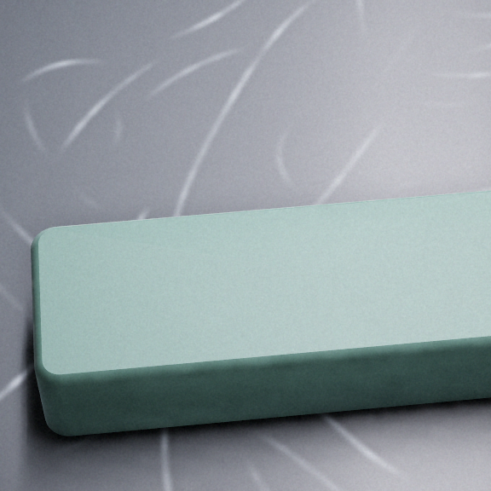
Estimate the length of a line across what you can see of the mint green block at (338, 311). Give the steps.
Actual span ≈ 4.9 cm
Edges: (329, 203), (348, 410)
Span in the image = √((348 − 329)² + (410 − 203)²) = 208 px
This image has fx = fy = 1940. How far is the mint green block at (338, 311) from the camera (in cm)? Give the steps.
Depth = focal length × actual span / span in the image = 1940 × 4.9 / 208 = 45.7 cm
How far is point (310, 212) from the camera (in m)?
0.455
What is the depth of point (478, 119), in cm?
50.6
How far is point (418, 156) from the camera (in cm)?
49.9
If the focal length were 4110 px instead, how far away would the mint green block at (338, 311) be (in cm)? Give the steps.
Depth = focal length × actual span / span in the image = 4110 × 4.9 / 208 = 96.8 cm
